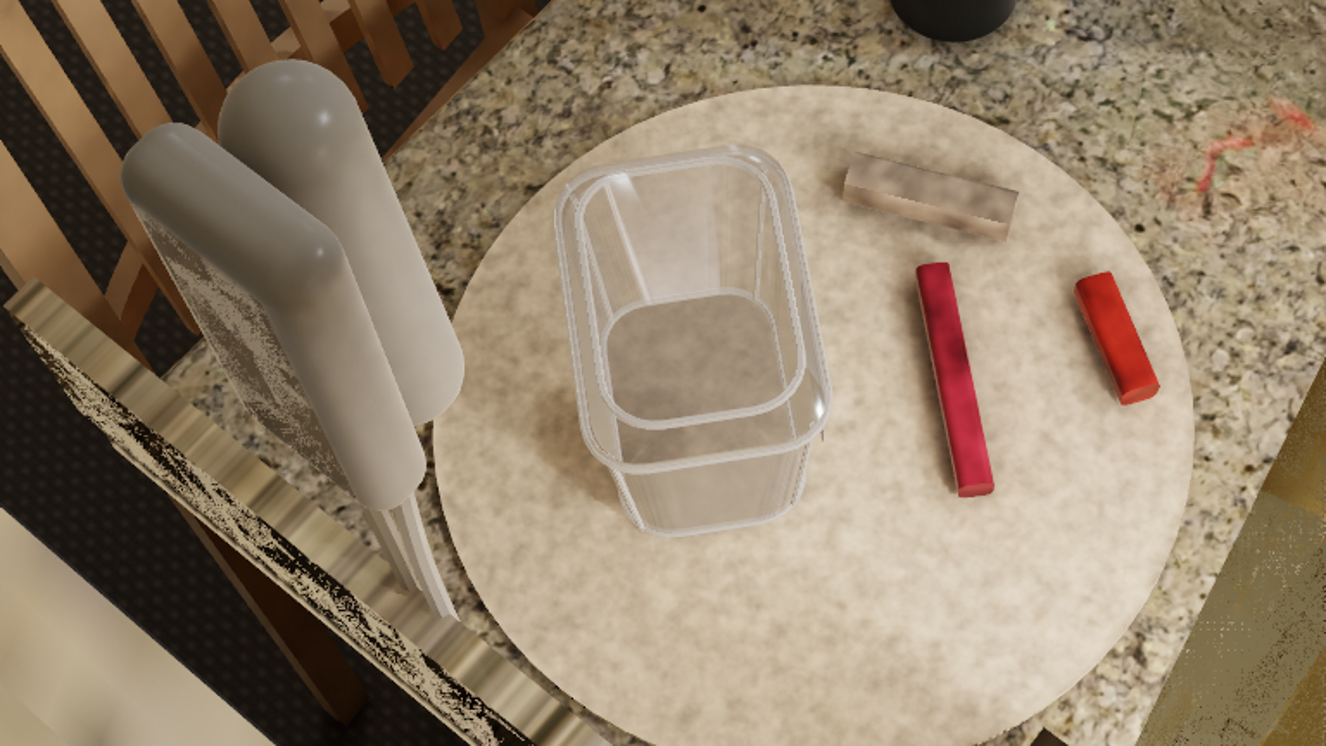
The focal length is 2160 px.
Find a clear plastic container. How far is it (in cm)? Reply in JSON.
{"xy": [674, 235], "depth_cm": 98.9}
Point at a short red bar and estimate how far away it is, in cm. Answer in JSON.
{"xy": [1116, 328], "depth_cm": 108.3}
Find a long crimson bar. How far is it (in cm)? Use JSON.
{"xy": [969, 422], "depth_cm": 106.7}
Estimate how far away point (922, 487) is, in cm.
107.1
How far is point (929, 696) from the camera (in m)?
1.025
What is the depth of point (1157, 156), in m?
1.151
